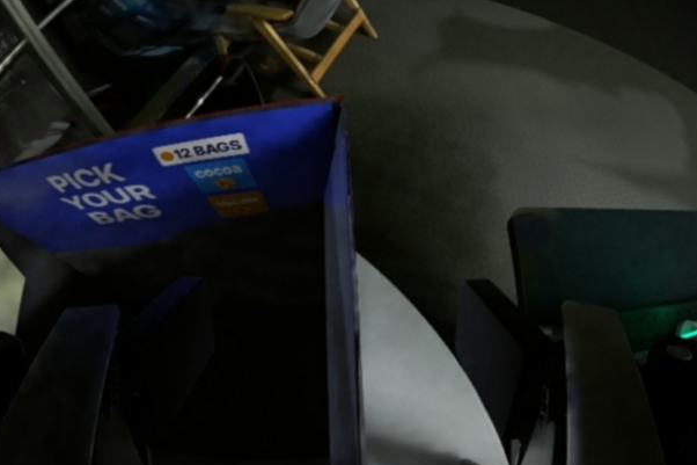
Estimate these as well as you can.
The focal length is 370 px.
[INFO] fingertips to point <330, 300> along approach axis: 1.8 in
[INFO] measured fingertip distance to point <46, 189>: 6.4 in
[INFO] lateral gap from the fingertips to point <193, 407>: 5.3 in to the left
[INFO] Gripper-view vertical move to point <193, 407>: Down
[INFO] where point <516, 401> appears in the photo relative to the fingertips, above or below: Below
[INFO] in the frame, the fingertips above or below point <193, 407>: Above
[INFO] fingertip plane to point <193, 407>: 6.3 in
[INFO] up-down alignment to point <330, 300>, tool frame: 0.7 in down
